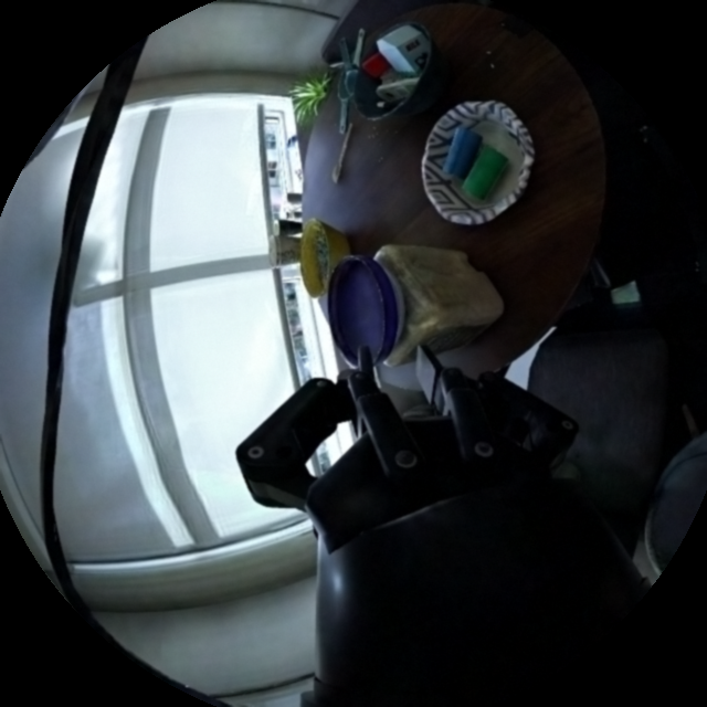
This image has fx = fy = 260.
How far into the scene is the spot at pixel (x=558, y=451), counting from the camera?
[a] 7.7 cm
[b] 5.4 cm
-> [a] 7.7 cm
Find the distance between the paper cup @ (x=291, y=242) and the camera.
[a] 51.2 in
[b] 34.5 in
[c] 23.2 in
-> [c] 23.2 in
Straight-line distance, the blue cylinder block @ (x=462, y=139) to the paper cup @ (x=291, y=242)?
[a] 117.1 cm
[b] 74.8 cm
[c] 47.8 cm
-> [c] 47.8 cm
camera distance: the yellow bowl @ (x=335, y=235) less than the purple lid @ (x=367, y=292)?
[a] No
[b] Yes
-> [a] No
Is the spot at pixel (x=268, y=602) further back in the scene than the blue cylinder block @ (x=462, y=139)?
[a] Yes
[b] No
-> [a] Yes
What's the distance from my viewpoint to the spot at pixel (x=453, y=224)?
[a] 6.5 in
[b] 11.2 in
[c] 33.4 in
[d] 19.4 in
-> [b] 11.2 in
